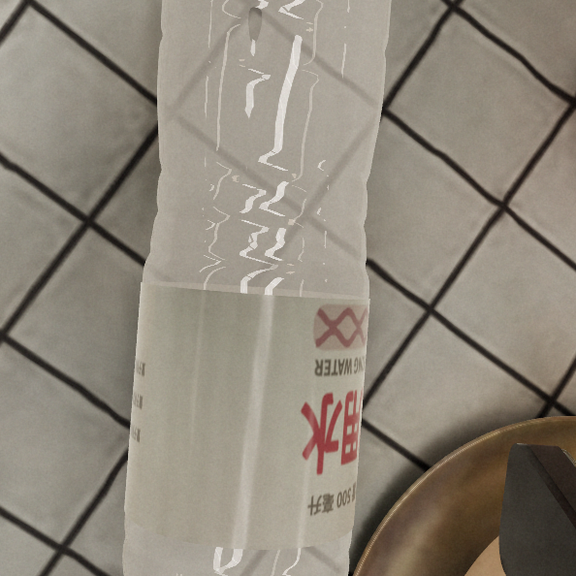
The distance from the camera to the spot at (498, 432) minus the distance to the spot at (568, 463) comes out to 0.113 m.
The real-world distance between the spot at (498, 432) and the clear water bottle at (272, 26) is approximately 0.132 m.
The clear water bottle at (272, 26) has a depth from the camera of 0.185 m.
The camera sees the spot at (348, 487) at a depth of 0.203 m.
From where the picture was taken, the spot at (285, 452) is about 0.189 m away.
